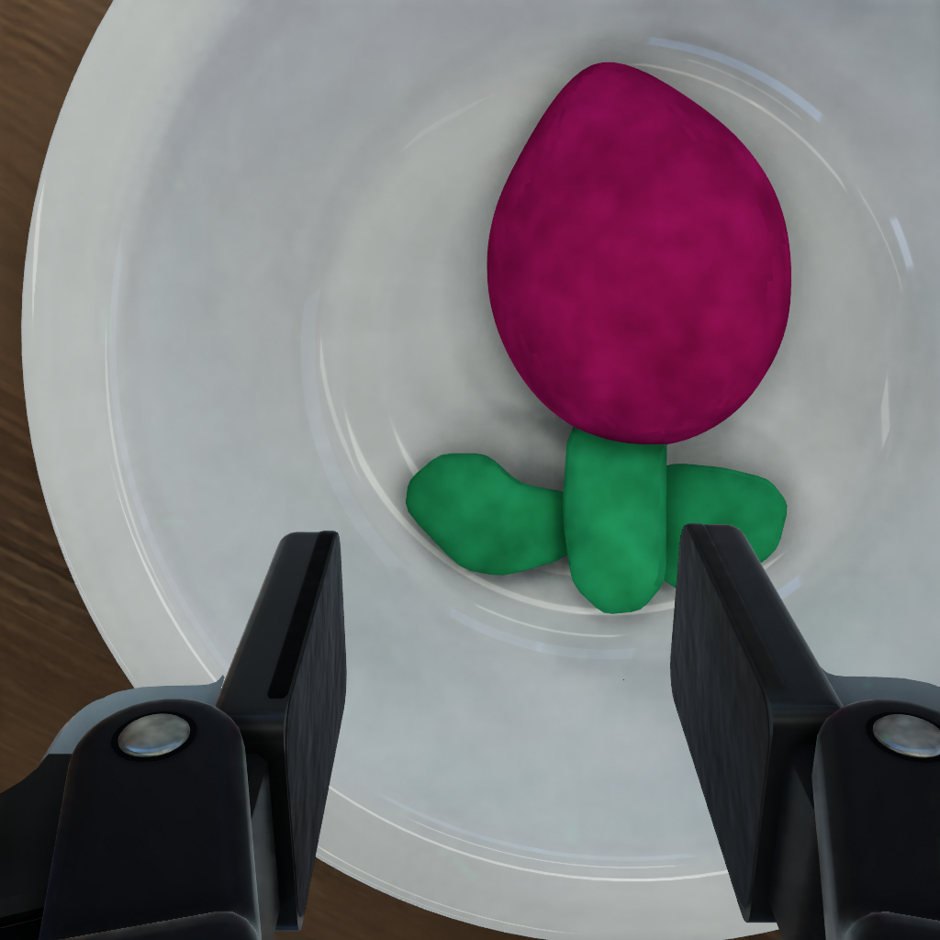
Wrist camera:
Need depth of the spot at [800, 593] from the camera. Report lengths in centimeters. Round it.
Somewhere near 23cm.
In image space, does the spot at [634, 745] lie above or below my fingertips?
The spot at [634, 745] appears below the fingertips in the 2D image.
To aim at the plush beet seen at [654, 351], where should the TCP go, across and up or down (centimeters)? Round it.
I'd say 3cm to the right and 1cm up.
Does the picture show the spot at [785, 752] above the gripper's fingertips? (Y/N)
N.
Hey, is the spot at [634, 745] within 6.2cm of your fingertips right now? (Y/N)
N
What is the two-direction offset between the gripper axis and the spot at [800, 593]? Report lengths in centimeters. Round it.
Go 7cm to the right and 5cm down.
